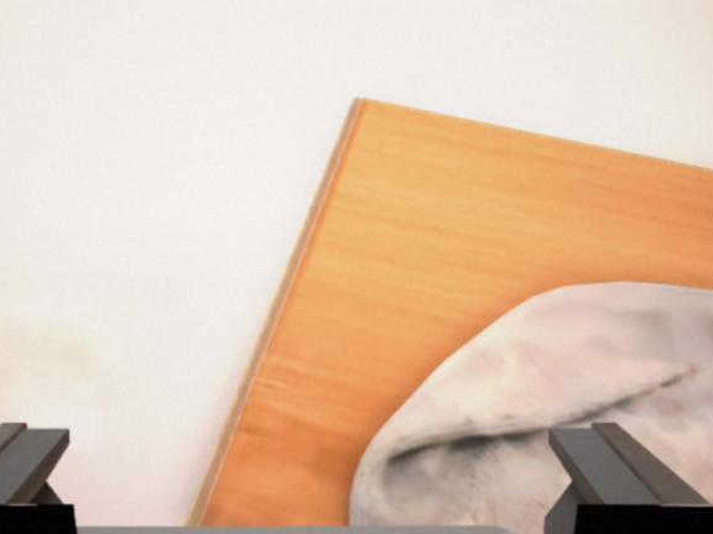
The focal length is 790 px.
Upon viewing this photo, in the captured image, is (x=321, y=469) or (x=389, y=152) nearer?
(x=321, y=469)

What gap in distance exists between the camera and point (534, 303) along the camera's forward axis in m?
0.29

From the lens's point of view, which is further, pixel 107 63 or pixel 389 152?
pixel 107 63

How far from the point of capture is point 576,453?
0.13 m

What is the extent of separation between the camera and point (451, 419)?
0.880ft

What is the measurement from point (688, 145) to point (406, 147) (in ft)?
0.50

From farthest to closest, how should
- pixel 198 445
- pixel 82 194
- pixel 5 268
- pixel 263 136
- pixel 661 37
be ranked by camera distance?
pixel 661 37
pixel 263 136
pixel 82 194
pixel 5 268
pixel 198 445

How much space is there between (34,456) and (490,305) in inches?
8.60

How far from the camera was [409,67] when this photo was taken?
435 mm

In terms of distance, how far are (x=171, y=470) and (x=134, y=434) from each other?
2.1 centimetres

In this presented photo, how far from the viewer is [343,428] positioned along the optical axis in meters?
0.28

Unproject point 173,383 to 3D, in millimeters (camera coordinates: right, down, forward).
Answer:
(-73, 47, 314)

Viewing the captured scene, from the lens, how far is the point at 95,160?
38.4cm

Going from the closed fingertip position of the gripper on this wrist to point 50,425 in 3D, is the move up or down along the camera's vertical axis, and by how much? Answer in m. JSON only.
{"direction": "down", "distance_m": 0.027}

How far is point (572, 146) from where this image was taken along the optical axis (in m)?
0.37

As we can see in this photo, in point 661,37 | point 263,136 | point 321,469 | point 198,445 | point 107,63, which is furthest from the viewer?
point 661,37

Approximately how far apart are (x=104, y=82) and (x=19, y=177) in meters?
0.07

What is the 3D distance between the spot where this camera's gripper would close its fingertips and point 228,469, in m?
0.13

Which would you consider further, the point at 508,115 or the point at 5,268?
the point at 508,115

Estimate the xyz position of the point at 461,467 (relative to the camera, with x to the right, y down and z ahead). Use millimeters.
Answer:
(34, 66, 261)

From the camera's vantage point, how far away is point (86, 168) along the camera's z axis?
0.38 meters

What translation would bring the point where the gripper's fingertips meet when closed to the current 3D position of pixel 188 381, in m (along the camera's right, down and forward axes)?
(-0.058, 0.012, 0.162)

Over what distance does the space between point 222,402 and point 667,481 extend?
8.62 inches

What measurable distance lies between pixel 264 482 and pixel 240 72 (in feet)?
0.79

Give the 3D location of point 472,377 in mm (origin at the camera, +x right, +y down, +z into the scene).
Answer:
(40, 39, 279)

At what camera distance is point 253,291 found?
0.34m

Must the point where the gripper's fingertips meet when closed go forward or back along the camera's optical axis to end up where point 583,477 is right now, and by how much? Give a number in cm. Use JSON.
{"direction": "back", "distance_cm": 3.4}
